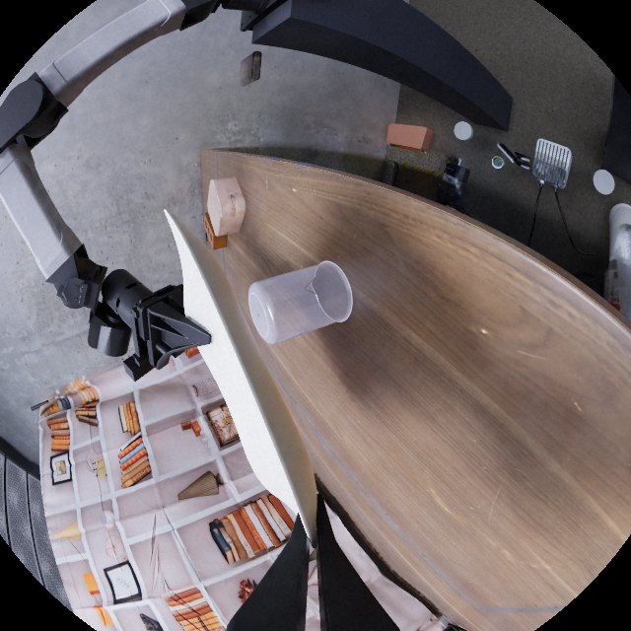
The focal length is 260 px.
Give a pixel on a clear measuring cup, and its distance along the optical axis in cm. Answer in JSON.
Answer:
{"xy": [276, 305], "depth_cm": 24.6}

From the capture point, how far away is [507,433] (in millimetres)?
159

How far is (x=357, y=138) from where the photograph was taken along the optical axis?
948 mm

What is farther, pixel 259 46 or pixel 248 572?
pixel 259 46

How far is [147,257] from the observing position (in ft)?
2.591

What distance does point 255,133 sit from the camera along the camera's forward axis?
29.23 inches

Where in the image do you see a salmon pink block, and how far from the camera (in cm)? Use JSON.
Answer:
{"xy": [409, 133], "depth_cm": 89.2}

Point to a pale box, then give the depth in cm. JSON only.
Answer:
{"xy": [222, 196], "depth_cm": 45.0}

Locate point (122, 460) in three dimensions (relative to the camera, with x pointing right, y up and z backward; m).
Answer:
(-0.582, -0.439, -0.565)

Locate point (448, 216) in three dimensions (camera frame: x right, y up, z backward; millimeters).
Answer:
(94, 70, -163)

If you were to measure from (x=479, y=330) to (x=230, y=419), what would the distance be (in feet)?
2.484

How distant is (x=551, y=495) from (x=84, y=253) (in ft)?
1.961

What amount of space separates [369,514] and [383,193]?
1.837 ft

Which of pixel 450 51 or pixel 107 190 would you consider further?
pixel 107 190

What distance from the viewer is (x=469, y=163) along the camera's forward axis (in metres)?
0.786

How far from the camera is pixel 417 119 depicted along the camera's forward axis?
0.881 m

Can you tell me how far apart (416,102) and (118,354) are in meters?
1.347

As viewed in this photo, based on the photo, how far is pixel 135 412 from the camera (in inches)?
26.99

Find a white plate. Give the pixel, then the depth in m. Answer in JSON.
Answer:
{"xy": [288, 467], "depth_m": 0.079}

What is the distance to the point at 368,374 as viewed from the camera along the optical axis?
0.304 meters

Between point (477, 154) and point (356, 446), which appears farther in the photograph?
point (477, 154)
